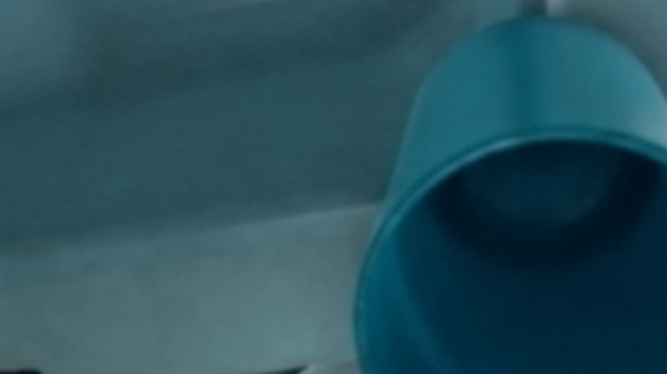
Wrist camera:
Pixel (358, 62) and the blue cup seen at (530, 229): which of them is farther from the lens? Pixel (358, 62).
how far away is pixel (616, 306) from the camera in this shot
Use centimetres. 22.1 centimetres.
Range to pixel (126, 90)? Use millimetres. 283 millimetres.
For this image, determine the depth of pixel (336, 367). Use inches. 12.9 inches.
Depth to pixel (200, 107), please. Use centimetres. 27.3 centimetres.
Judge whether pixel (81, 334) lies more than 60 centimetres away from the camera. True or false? False.
